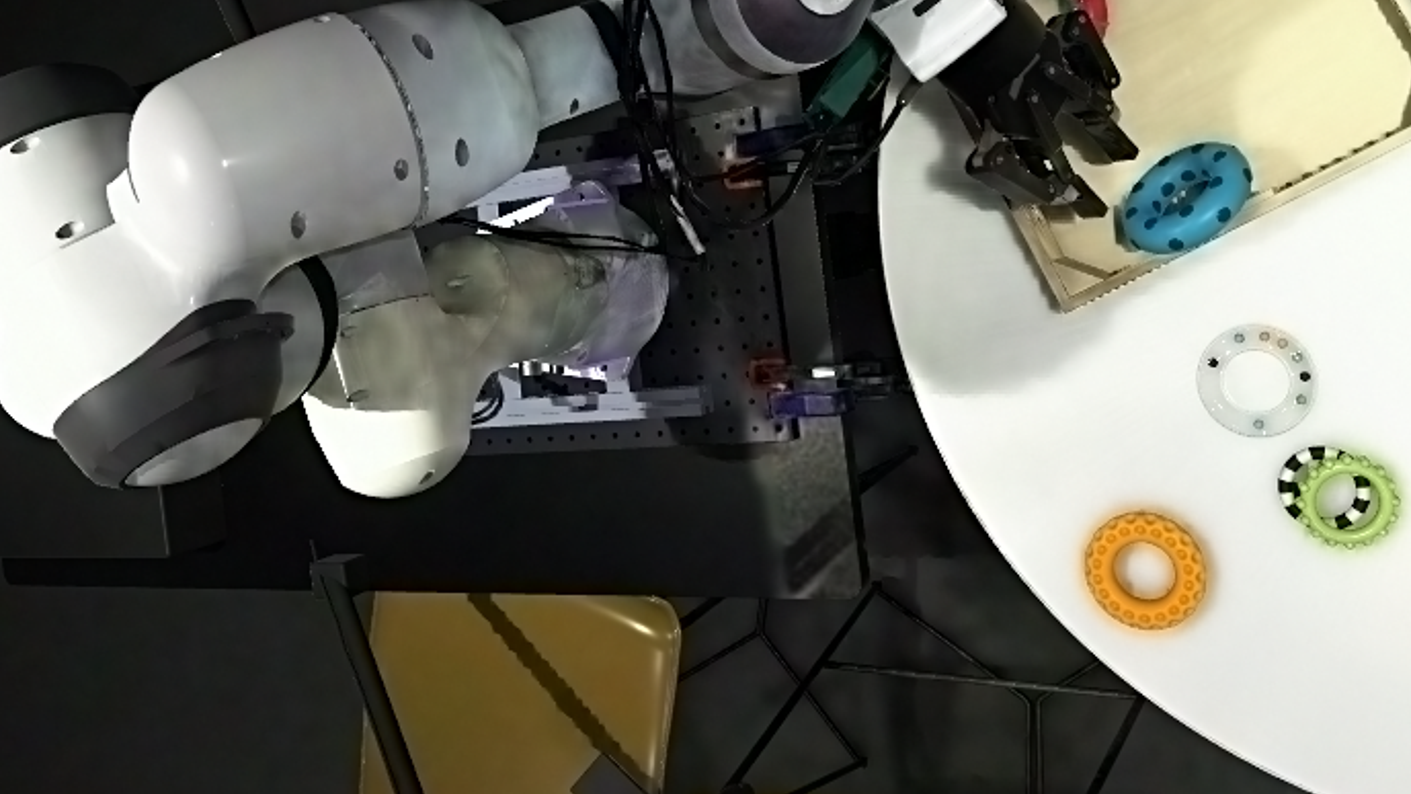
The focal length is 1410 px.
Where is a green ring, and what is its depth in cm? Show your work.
Position in the image: (1319, 472)
Edge pixels: (1338, 460), (1356, 543)
Apparent size = sqrt((1356 - 1338)^2 + (543 - 460)^2) = 85 px
Real size: about 6.2 cm
Depth = focal length * real size / apparent size = 1410 * 6.2 / 85 = 102.8 cm
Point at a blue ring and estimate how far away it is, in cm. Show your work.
Position in the image: (1192, 220)
Edge pixels: (1124, 230), (1250, 166)
Apparent size = sqrt((1250 - 1124)^2 + (230 - 166)^2) = 141 px
Real size: about 9.5 cm
Depth = focal length * real size / apparent size = 1410 * 9.5 / 141 = 95.0 cm
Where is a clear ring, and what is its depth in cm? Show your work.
Position in the image: (1297, 360)
Edge pixels: (1258, 322), (1258, 439)
Apparent size = 439 - 322 = 117 px
Real size: about 8.4 cm
Depth = focal length * real size / apparent size = 1410 * 8.4 / 117 = 101.2 cm
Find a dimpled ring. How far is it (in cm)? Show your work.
Position in the image: (1194, 579)
Edge pixels: (1105, 611), (1185, 531)
Apparent size = sqrt((1185 - 1105)^2 + (611 - 531)^2) = 113 px
Real size: about 8.6 cm
Depth = focal length * real size / apparent size = 1410 * 8.6 / 113 = 107.3 cm
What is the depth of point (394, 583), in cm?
152.8
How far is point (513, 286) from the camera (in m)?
1.091
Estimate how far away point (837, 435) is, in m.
1.268
